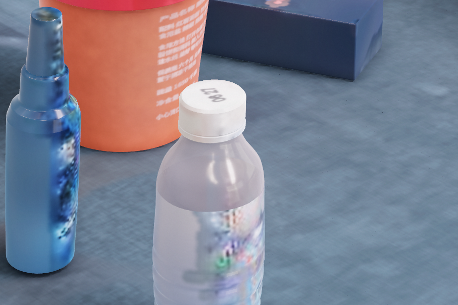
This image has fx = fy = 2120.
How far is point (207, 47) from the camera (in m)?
1.409
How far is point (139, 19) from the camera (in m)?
1.247
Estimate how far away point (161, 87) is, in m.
1.284
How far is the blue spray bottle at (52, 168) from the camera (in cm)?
114.6
